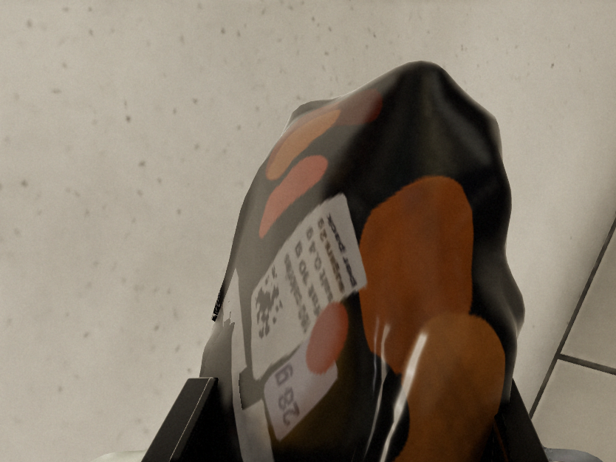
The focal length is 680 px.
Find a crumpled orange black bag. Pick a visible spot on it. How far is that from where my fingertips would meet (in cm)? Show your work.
Where the fingertips would meet: pixel (353, 406), depth ≈ 16.2 cm
Crumpled orange black bag: pixel (415, 376), depth ≈ 12.6 cm
Forward = object depth − fingertip depth = 12.6 − 16.2 = -3.6 cm
Right of the fingertips ≈ 1.3 cm
Down from the fingertips ≈ -1.2 cm
Total distance = √(forward² + right² + down²) = √((-3.6)² + 1.3² + (-1.2)²) = 4.0 cm
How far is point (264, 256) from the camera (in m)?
0.155
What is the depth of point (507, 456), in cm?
12.3
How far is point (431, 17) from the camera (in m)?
0.407
